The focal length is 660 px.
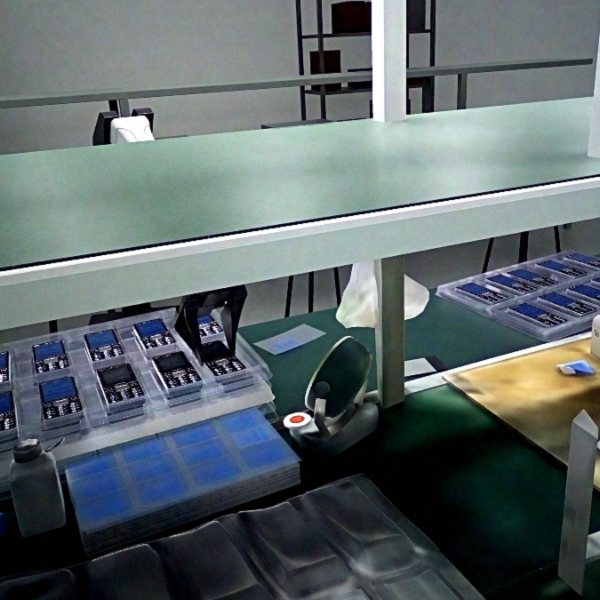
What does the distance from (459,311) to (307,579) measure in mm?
831

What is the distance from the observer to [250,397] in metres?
0.990

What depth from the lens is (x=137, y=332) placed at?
1137 millimetres

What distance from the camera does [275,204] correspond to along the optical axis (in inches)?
18.04

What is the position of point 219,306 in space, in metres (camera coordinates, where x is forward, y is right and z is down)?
(1.061, -0.130, 0.010)

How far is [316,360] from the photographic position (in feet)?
3.962

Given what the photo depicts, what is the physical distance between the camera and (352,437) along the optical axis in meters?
0.943

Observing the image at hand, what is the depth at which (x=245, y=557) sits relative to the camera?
0.686 metres

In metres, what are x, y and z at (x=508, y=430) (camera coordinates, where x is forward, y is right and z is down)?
(0.967, 0.307, 0.193)

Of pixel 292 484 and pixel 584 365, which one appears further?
pixel 584 365

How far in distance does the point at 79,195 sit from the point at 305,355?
75.6 cm

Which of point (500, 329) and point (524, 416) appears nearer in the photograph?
point (524, 416)

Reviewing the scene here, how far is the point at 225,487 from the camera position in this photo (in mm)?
832

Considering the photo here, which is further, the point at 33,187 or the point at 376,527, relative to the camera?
the point at 376,527

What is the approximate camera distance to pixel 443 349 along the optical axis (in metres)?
1.220

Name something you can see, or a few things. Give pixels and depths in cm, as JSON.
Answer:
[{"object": "bottle", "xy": [48, 499], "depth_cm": 80.6}]

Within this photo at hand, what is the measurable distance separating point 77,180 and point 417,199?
0.313 m

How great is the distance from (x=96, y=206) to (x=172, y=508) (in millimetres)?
456
